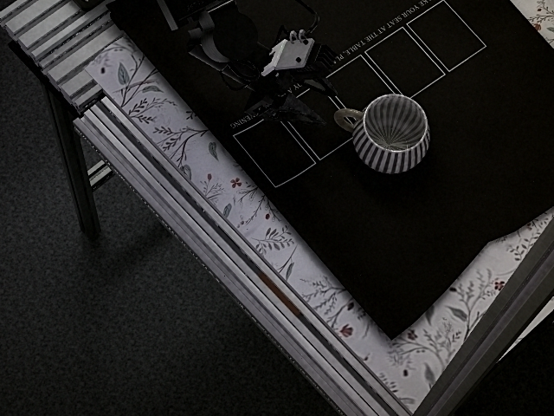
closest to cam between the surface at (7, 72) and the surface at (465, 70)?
The surface at (465, 70).
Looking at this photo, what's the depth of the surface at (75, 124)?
1.67 m.
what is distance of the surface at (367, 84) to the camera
1.70 m.
